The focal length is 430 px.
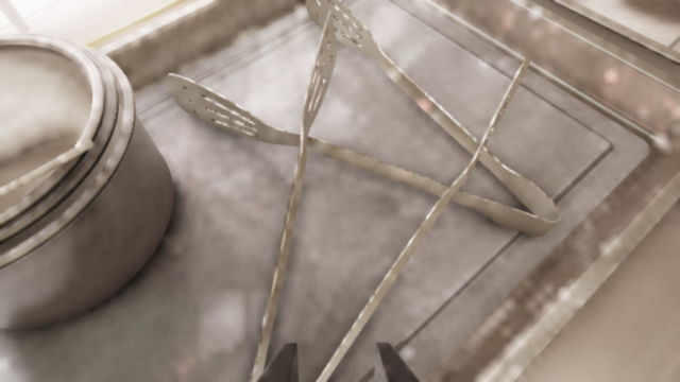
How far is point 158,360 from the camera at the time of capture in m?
0.264

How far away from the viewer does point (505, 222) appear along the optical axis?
299 millimetres

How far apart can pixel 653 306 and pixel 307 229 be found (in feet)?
0.757

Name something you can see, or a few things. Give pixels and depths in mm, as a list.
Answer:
- steel pot (136,211): 270 mm

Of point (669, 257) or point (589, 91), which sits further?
point (589, 91)

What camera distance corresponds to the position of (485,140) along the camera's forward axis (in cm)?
27.4

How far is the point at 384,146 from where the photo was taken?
0.346m

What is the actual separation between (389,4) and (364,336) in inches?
13.25

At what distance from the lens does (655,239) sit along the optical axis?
0.298m

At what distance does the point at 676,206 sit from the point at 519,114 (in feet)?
0.426

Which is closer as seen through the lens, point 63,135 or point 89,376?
point 89,376

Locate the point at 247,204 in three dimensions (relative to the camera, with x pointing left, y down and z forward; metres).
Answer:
(0.070, 0.010, 0.321)

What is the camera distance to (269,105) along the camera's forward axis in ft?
1.229

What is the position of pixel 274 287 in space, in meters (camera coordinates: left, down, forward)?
(0.040, 0.059, 0.264)

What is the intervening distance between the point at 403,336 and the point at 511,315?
67mm

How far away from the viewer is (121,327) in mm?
276

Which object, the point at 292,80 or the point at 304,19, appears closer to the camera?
the point at 292,80

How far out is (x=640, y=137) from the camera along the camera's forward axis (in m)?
0.344
